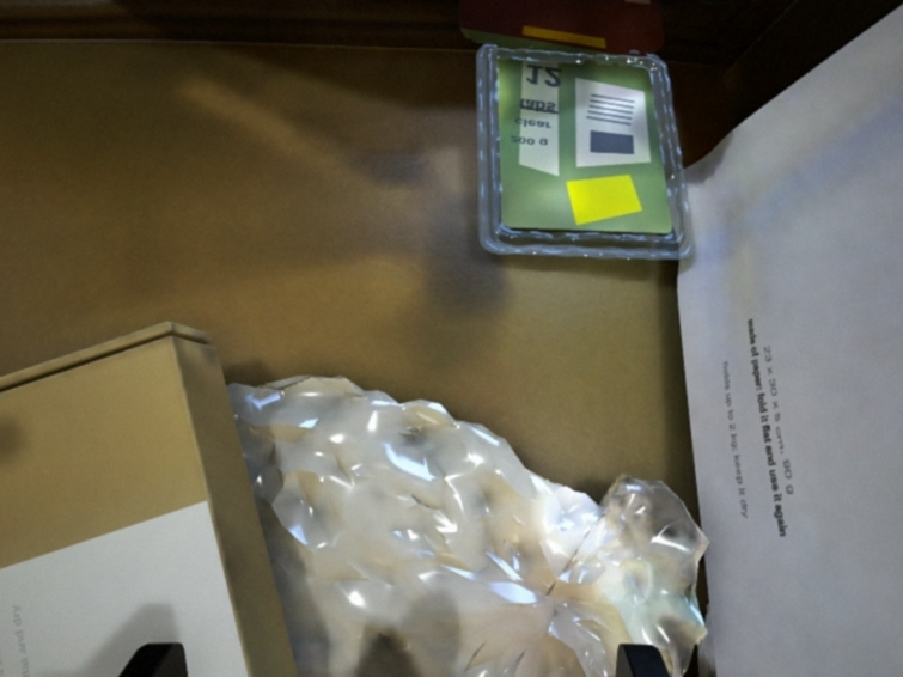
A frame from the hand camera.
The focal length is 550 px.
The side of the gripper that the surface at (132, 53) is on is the left.
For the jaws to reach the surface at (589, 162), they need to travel 6 cm to the right, 10 cm up and 15 cm forward.
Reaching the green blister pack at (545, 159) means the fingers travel 5 cm to the right, 10 cm up and 15 cm forward.
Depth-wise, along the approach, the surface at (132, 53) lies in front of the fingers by 19 cm.
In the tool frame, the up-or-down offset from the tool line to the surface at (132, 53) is 15 cm up.
